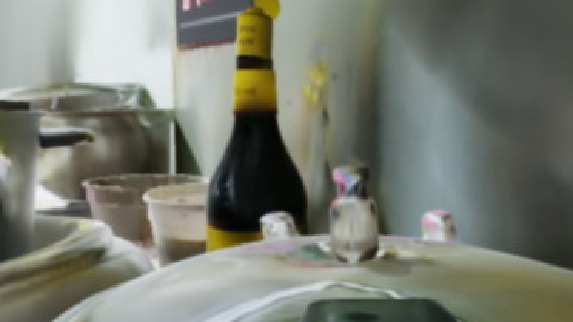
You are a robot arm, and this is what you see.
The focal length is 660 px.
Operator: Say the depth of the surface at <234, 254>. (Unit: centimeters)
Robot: It's roughly 32.4 centimeters from the lens.
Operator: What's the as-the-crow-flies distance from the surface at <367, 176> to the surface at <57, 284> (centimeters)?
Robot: That's roughly 31.9 centimeters.
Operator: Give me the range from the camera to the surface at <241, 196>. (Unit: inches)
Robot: It's roughly 21.6 inches from the lens.
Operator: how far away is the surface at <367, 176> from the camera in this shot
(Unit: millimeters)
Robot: Depth: 294 millimeters.
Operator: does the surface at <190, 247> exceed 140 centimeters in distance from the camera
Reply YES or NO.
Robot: NO.
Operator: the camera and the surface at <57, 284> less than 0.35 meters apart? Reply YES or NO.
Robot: NO.
